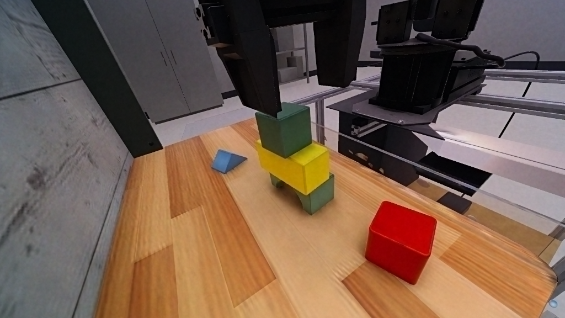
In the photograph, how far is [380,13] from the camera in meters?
0.267

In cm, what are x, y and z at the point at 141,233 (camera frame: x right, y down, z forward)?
(-12.7, 6.7, 17.0)

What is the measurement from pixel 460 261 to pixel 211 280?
15.8 centimetres

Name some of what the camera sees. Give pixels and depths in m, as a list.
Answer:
- red cube (396, 250): 0.103 m
- blue wedge block (229, 163): 0.233 m
- green block (283, 132): 0.125 m

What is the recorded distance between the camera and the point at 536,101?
28.2 centimetres

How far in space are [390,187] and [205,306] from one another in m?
0.172

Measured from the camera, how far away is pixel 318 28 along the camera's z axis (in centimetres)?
11.9

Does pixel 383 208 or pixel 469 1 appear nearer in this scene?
pixel 383 208

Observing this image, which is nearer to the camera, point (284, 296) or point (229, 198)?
point (284, 296)

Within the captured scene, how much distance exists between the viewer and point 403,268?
0.349 ft

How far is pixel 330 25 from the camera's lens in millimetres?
113

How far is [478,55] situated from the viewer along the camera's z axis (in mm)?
184

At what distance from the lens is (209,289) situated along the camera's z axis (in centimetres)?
12.3

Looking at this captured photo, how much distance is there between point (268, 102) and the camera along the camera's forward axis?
0.091 metres

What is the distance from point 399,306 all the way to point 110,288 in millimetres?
186

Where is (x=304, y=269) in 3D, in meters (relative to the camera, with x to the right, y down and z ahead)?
(0.015, 0.073, 0.125)

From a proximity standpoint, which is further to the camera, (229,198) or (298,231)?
(229,198)

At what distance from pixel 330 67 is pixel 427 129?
0.619ft
